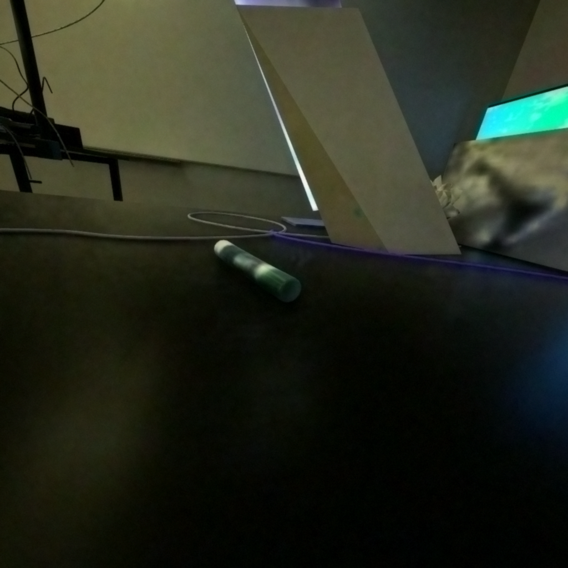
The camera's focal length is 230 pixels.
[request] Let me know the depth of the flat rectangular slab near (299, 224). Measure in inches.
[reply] 18.9
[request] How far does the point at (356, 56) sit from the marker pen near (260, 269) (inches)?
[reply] 10.8
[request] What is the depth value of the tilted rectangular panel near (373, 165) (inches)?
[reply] 11.5
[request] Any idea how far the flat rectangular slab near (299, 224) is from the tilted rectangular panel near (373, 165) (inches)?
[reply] 8.1
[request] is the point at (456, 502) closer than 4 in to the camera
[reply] yes
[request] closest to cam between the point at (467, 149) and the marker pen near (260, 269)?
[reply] marker pen near (260, 269)
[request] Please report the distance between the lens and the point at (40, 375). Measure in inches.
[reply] 3.3
